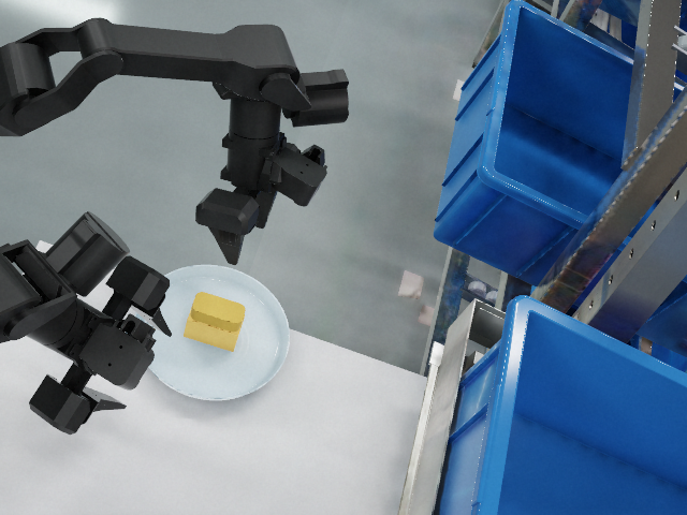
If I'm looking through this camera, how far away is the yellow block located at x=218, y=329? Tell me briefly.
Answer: Depth: 1.36 m.
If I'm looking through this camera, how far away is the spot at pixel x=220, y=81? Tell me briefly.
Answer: Looks like 1.23 m.
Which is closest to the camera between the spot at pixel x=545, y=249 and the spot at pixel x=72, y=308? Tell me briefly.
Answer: The spot at pixel x=72, y=308 is nearer.
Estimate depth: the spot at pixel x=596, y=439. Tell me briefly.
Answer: About 1.31 m from the camera.
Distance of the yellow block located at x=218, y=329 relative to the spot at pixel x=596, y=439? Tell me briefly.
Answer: I get 0.44 m.
